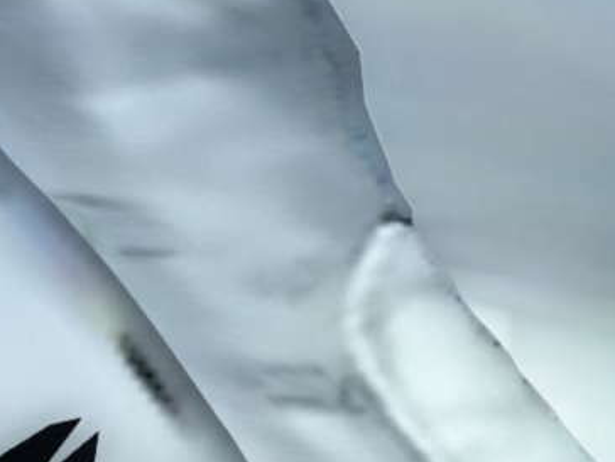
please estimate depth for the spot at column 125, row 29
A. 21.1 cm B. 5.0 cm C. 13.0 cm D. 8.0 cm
A. 21.1 cm
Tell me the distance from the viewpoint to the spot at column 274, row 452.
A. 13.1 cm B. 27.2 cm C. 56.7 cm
B. 27.2 cm
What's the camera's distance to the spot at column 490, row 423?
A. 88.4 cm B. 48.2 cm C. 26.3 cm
C. 26.3 cm
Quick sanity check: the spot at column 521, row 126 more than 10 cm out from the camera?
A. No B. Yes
B. Yes
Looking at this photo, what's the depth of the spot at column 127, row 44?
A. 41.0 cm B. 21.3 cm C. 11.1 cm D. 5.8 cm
B. 21.3 cm
